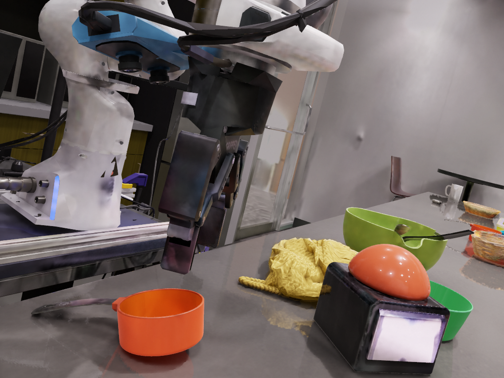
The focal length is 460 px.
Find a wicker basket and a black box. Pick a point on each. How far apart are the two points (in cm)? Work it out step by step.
Wicker basket: at (483, 245), depth ≈ 116.5 cm
Black box: at (377, 300), depth ≈ 44.5 cm
Gap across the image ≈ 41.8 cm
Depth gap = 116.5 - 44.5 = 72.0 cm
Total distance = √(gap across the image² + depth gap²) = √(41.8² + 72.0²) = 83.3 cm
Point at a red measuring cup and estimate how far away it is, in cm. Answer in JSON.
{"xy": [170, 328], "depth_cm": 37.1}
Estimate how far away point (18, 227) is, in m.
0.789
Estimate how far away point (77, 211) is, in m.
0.792
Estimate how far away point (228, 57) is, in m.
0.346
